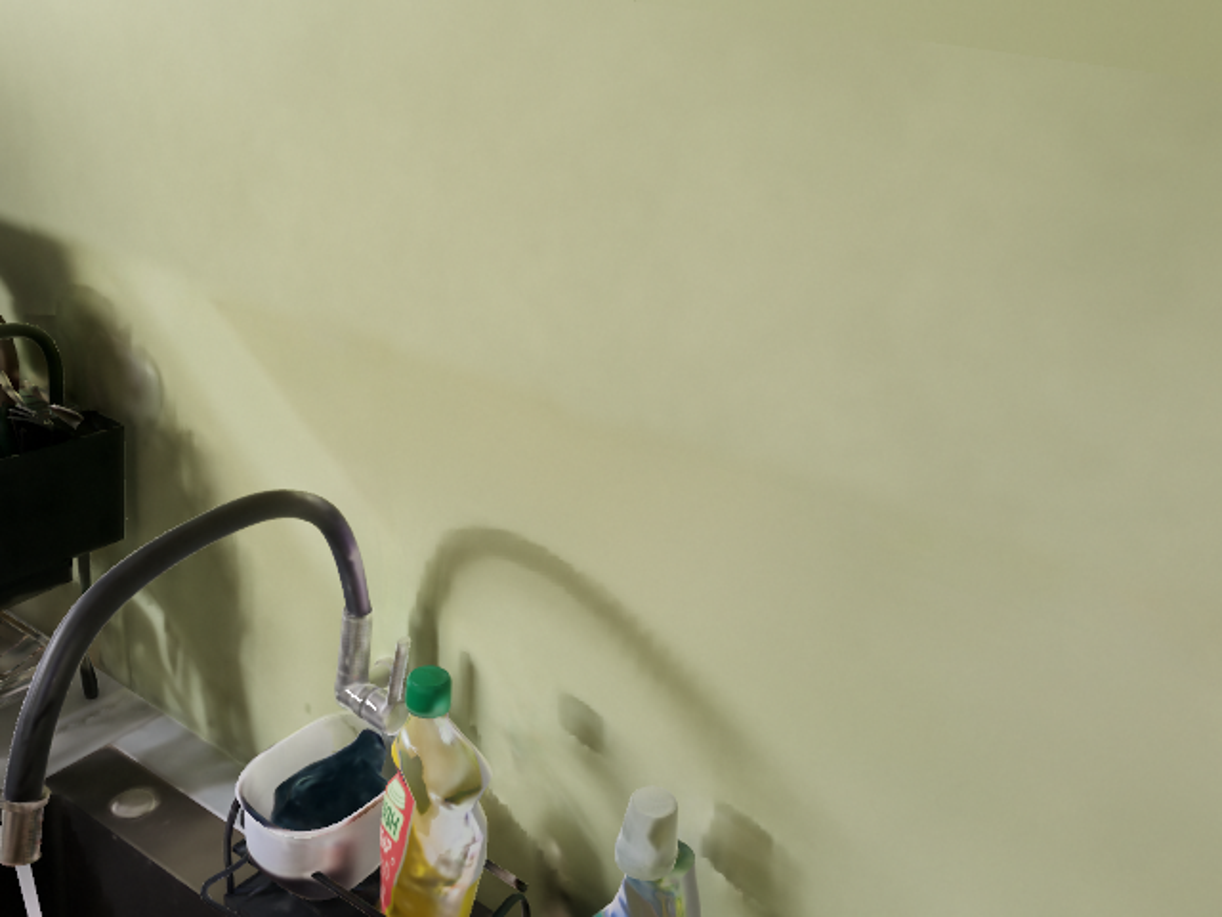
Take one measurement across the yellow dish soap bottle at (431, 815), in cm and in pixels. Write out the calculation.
True size ≈ 7.9 cm
Endpoints: (381, 812), (486, 819)
Size in pixels = sqrt((486 - 381)^2 + (819 - 812)^2) = 105 px
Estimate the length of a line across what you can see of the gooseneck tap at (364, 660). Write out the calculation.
True size ≈ 8.7 cm
Endpoints: (359, 718), (369, 613)
Size in pixels = sqrt((369 - 359)^2 + (718 - 613)^2) = 105 px
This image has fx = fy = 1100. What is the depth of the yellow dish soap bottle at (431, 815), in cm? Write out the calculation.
Distance = focal length * true size / size in pixels = 1100 * 7.9 / 105 = 82.8 cm
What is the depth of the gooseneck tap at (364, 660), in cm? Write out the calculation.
Distance = focal length * true size / size in pixels = 1100 * 8.7 / 105 = 91.1 cm
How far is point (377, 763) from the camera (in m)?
0.899
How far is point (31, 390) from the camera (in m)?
1.092
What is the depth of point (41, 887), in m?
1.044
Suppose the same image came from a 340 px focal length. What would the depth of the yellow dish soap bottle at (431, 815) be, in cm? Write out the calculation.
Distance = focal length * true size / size in pixels = 340 * 7.9 / 105 = 25.6 cm
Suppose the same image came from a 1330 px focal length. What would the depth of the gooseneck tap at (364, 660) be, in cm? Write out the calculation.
Distance = focal length * true size / size in pixels = 1330 * 8.7 / 105 = 110.2 cm
